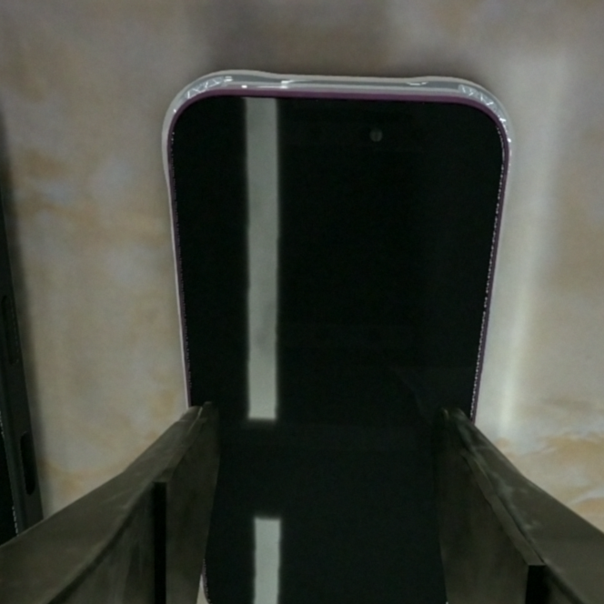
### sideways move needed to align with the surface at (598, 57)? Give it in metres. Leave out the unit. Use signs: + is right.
0.059

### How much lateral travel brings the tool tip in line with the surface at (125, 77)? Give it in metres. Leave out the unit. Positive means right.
-0.045

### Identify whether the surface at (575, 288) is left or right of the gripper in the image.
right

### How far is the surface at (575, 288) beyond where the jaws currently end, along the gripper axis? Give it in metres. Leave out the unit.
0.041

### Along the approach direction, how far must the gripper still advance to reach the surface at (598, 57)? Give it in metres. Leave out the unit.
0.067

